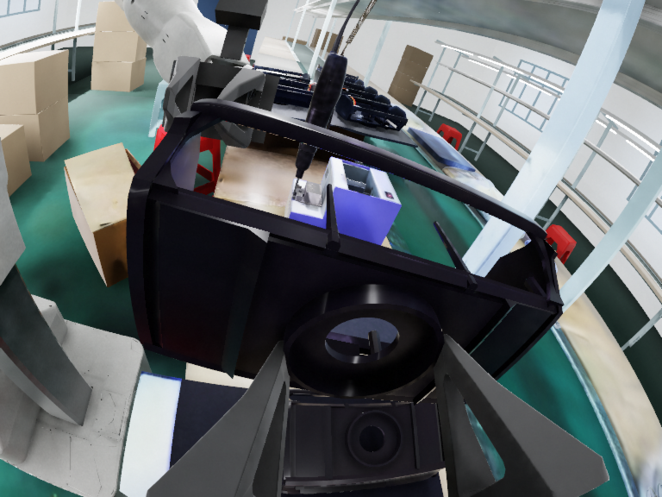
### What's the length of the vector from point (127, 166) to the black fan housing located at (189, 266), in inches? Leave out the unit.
61.2

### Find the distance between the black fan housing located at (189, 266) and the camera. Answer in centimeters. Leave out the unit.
9.2

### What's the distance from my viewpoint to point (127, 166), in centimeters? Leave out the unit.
125.0

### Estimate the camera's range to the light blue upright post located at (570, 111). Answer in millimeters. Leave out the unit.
274

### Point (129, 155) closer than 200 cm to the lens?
Yes.

